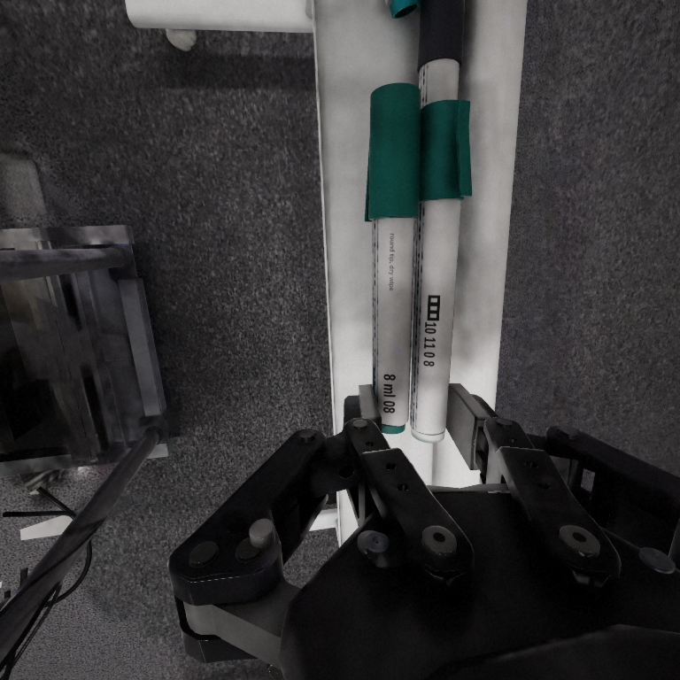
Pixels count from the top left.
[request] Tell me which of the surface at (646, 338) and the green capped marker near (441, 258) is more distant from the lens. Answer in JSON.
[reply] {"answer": "surface at (646, 338)"}
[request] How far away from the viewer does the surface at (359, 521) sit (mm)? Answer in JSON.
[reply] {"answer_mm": 103}
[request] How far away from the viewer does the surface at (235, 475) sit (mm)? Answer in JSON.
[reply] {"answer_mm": 1071}
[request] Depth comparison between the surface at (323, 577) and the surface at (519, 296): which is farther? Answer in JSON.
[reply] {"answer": "surface at (519, 296)"}
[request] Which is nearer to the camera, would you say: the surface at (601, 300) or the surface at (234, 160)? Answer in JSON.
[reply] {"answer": "surface at (234, 160)"}
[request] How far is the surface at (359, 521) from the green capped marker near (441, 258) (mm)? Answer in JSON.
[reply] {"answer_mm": 100}
